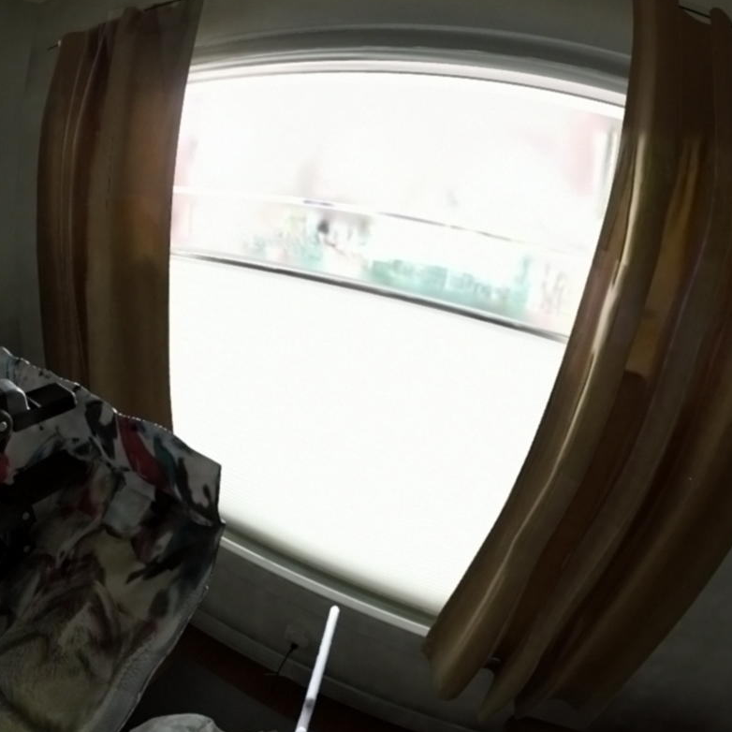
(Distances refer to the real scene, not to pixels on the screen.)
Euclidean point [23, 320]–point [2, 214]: 0.49 m
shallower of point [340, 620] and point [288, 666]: point [340, 620]
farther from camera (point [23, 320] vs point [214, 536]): point [23, 320]
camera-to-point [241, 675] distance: 1.53 m
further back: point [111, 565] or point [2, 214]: point [2, 214]
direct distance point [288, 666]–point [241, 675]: 0.22 m
